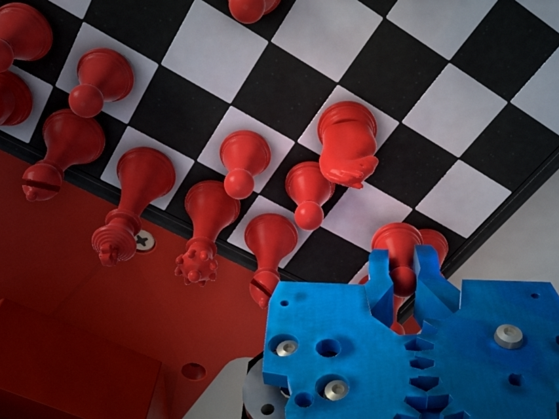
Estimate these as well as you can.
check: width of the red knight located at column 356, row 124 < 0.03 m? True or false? true
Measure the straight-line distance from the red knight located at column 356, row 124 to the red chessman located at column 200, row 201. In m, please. 0.05 m
